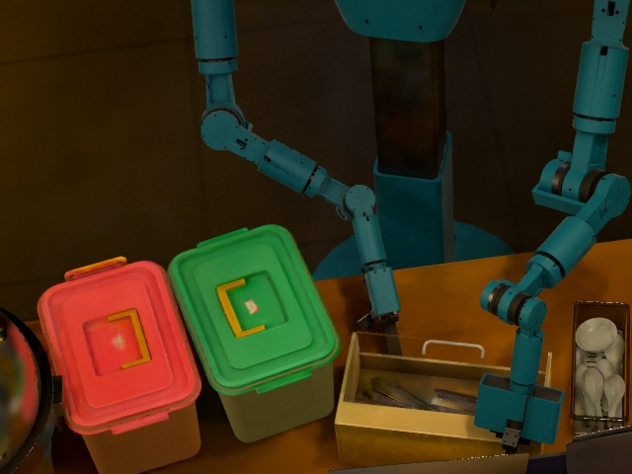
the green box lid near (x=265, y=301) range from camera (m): 3.20
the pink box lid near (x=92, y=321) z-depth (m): 3.20
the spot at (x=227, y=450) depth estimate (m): 3.25
